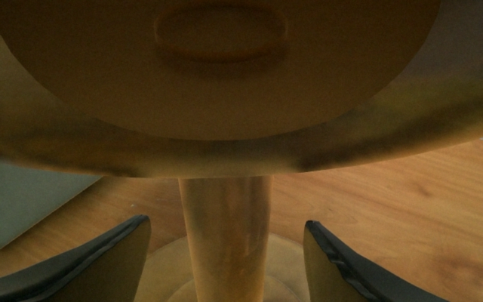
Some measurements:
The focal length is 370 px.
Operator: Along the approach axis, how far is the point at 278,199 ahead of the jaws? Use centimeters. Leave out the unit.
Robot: 9
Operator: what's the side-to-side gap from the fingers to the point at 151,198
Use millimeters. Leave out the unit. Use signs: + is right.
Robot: -66
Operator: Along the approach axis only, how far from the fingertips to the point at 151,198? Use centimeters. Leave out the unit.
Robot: 9
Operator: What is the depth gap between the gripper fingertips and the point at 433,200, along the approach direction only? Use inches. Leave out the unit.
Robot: 4
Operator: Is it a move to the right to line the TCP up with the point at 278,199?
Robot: Yes
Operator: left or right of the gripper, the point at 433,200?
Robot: right
